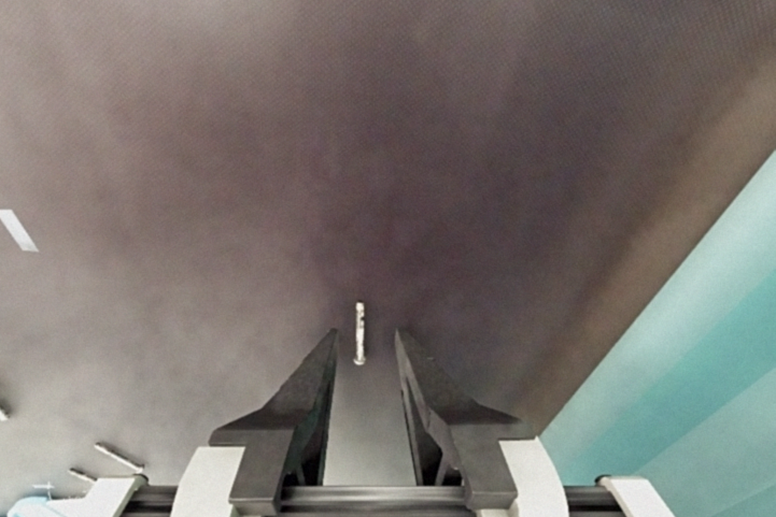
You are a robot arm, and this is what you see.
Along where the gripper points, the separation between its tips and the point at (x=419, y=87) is 0.01 metres.
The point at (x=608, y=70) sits 0.14 metres from the gripper's fingertips.
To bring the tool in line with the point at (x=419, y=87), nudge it right.
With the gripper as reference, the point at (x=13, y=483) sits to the left.
